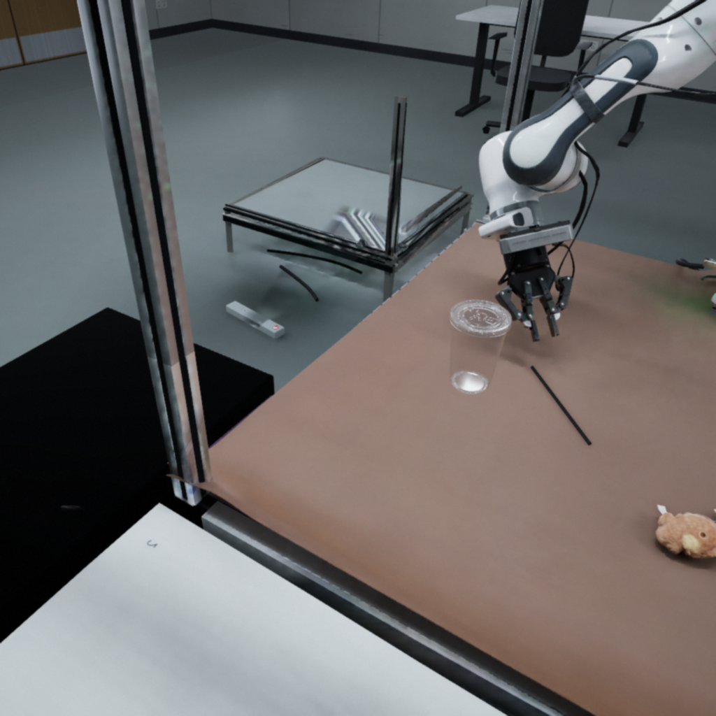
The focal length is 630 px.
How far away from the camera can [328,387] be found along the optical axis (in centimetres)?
111.1

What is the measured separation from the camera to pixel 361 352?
47.11 inches

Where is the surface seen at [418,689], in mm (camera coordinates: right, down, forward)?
(67, 368, 704)

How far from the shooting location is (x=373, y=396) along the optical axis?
3.591 feet

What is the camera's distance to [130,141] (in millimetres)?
582

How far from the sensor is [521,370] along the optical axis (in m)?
1.167

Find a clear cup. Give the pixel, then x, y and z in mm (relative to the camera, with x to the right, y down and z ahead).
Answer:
(472, 373), at (192, 26, 1067)

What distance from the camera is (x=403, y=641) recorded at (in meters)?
0.758

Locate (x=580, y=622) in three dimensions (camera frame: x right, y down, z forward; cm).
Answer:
(26.8, 31.8, 76.3)

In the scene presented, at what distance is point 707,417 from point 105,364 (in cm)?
110.1

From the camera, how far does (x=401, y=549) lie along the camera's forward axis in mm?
838

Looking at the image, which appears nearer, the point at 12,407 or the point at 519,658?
the point at 519,658

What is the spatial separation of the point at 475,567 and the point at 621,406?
449 mm

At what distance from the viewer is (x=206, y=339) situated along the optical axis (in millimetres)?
2510

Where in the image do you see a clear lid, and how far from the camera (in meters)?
(495,319), 1.043 meters

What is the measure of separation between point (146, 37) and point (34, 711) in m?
0.684

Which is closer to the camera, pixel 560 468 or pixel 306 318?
pixel 560 468

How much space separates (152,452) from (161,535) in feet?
0.734

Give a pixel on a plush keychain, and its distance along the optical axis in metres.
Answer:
(689, 537), 0.825 metres

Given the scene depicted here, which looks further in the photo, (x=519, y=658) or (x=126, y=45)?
(x=519, y=658)
